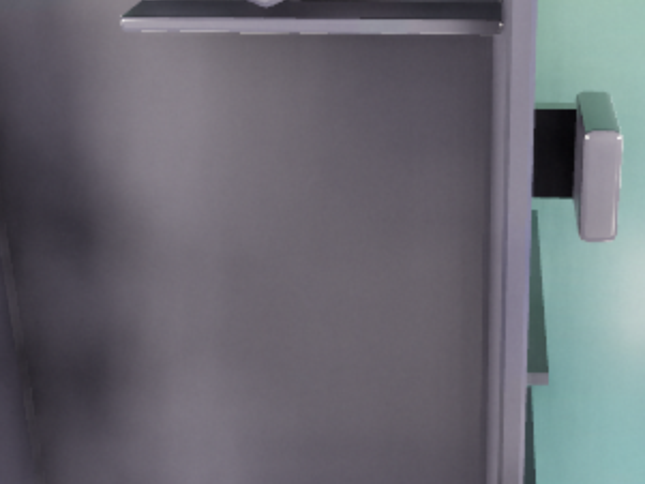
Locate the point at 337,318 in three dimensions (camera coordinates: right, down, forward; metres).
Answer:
(0.002, 0.011, 0.185)

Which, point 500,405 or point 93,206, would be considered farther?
point 93,206

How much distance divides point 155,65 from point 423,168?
1.52 inches

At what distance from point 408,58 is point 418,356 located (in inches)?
1.76

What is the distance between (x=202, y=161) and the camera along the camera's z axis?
0.178m

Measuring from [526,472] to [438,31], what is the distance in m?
0.069

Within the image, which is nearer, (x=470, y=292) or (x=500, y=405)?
(x=500, y=405)

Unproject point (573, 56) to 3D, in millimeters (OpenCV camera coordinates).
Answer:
(34, -25, 168)

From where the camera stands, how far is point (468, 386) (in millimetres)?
187

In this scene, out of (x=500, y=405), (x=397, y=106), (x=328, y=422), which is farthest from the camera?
(x=328, y=422)

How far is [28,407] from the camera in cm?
19.7

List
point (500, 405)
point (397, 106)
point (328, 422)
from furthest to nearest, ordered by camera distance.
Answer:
point (328, 422), point (397, 106), point (500, 405)

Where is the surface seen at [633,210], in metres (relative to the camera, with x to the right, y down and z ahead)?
(0.044, -0.004, 0.175)

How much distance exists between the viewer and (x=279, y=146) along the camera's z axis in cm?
17.6

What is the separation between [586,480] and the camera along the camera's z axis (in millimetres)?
193

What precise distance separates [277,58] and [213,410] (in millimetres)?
56

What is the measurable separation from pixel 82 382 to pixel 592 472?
0.079m

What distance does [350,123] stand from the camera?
0.569 ft

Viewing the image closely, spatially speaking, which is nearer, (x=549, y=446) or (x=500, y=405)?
(x=500, y=405)

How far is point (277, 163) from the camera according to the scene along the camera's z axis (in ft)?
0.581

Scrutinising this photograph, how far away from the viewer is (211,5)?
12.6 centimetres

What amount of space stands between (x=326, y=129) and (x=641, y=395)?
6.2 cm

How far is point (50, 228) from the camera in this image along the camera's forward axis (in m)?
0.185
